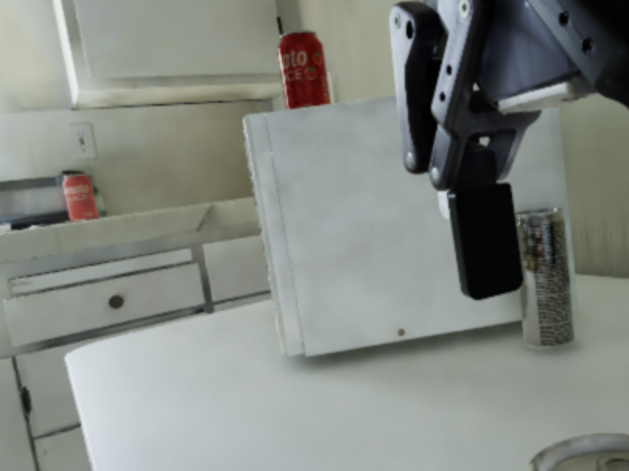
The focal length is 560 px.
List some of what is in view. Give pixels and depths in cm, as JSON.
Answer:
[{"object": "tall can", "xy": [550, 303], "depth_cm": 59.5}, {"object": "red can", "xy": [302, 44], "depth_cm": 78.8}]

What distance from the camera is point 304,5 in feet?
5.95

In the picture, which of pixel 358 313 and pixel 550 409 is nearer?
pixel 550 409

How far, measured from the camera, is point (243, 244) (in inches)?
60.33

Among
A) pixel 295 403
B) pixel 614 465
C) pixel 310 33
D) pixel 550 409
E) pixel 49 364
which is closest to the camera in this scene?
pixel 614 465

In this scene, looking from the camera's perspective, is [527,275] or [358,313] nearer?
[527,275]

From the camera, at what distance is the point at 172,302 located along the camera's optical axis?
4.798 ft

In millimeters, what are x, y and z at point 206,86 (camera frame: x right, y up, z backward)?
(-318, 447, -1753)

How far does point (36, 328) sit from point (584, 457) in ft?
4.53

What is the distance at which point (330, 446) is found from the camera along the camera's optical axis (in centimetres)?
46.8

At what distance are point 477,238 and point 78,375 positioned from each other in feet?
2.54

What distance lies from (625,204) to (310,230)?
534 mm

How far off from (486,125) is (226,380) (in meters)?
0.59

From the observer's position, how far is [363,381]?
608mm

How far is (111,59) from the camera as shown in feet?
5.35

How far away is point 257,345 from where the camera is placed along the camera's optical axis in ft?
2.72

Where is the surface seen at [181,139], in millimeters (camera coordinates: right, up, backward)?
(-449, 329, -2008)

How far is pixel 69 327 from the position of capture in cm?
137.3
